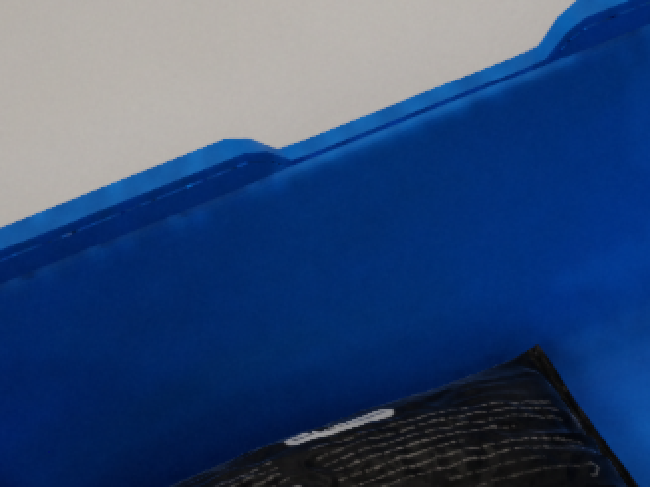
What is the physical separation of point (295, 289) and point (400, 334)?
0.031m

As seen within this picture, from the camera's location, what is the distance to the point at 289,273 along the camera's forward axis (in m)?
0.723

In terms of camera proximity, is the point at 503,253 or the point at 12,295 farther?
the point at 503,253

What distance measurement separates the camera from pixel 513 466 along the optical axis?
69.6 cm

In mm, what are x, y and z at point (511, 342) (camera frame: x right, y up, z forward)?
(43, -23, 757)

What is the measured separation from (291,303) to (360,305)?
0.018 metres

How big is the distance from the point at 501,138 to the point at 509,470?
8.2 centimetres

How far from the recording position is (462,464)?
693 mm

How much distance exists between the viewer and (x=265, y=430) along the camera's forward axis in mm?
735

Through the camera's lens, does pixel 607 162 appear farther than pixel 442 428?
Yes

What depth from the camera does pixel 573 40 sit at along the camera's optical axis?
28.98 inches

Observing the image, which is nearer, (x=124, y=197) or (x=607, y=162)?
(x=124, y=197)

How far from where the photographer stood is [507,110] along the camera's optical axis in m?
0.734

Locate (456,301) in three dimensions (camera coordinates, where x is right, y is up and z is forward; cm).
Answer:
(3.0, -1.3, 74.6)

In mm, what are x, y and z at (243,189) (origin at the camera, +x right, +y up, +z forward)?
(-18, 12, 711)

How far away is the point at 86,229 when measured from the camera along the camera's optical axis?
2.286 feet

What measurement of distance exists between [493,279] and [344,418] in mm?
55

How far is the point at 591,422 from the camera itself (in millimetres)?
733

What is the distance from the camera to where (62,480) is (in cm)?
71.6

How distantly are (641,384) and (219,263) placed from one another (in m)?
0.109
